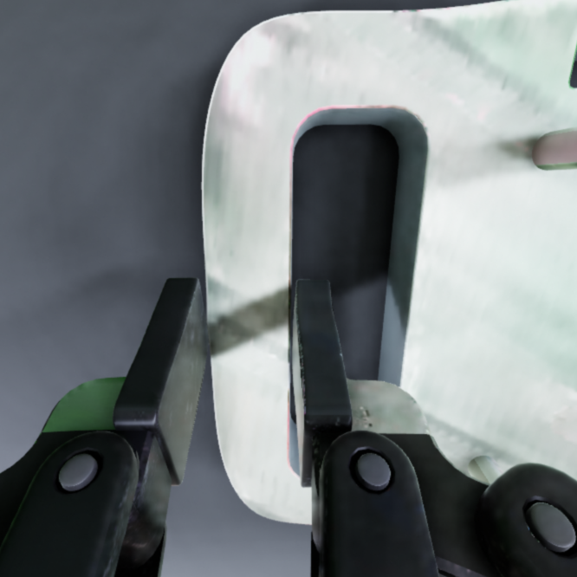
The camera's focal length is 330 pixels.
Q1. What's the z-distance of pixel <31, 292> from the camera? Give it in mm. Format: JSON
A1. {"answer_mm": 104}

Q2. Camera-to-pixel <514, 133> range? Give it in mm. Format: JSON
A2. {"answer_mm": 68}

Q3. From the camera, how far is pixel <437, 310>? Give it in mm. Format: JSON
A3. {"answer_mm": 79}

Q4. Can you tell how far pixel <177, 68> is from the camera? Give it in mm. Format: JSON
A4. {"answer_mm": 84}

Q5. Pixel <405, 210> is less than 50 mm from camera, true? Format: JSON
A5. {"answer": false}

